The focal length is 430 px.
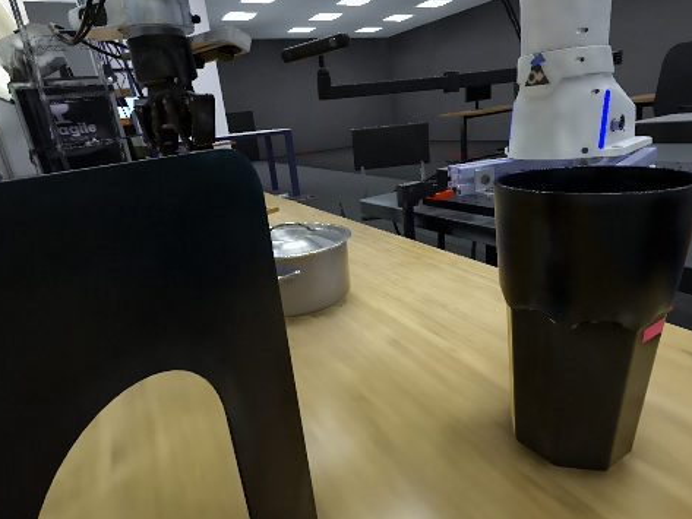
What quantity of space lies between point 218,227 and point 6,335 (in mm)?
52

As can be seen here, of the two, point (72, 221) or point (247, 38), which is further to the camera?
point (247, 38)

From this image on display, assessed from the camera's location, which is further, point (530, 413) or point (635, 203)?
point (530, 413)

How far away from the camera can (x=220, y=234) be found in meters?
0.11

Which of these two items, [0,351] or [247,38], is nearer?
[0,351]

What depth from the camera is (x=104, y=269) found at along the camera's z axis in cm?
8.1

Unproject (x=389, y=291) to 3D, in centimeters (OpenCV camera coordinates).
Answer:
(4.3, 3.1, 41.4)

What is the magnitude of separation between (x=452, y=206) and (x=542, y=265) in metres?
0.51

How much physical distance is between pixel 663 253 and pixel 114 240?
17.1 cm

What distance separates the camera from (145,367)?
0.297 feet

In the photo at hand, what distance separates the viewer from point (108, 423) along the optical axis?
260 millimetres

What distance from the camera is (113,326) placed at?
8.3 centimetres

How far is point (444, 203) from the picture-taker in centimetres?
67.4

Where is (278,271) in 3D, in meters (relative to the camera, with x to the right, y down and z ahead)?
(-0.056, 0.010, 0.357)

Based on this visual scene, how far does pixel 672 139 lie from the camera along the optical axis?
42.98 inches

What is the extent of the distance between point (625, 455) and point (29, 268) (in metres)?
0.24

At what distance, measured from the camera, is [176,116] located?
533 millimetres
